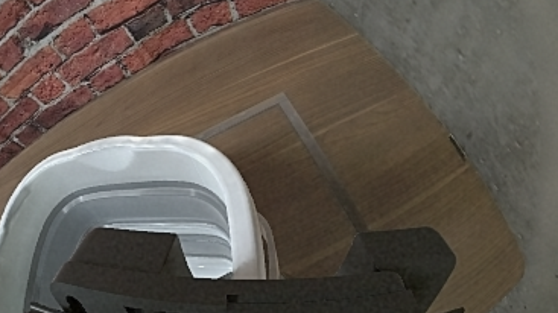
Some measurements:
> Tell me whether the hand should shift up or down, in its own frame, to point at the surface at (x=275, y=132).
down
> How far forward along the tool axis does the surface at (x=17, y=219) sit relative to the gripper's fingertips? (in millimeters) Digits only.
36
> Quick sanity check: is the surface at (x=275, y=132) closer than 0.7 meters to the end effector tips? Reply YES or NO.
YES.
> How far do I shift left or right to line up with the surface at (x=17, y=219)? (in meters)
0.214 to the left
